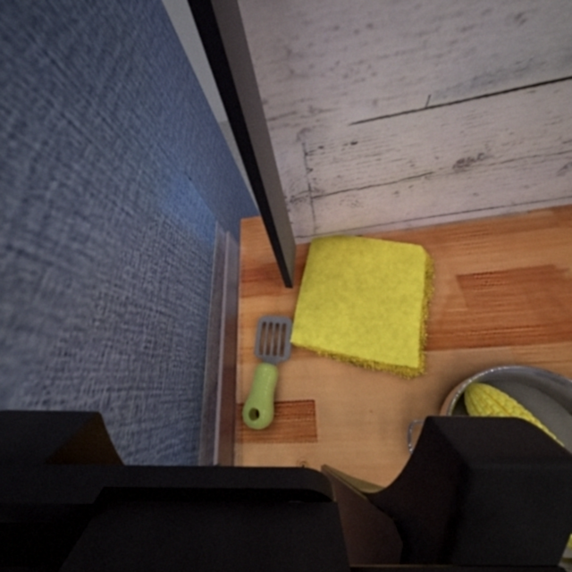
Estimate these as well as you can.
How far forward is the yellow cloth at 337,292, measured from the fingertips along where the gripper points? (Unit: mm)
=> ~113 millimetres.
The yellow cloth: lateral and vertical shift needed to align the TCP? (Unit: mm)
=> Right: 53 millimetres, up: 64 millimetres.
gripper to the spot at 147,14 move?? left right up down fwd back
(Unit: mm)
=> Left: 98 millimetres, up: 280 millimetres, forward: 144 millimetres.
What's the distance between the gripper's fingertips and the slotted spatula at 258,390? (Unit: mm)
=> ~70 millimetres.
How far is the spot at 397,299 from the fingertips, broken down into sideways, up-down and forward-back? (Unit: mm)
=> Right: 101 millimetres, up: 62 millimetres, forward: 99 millimetres.
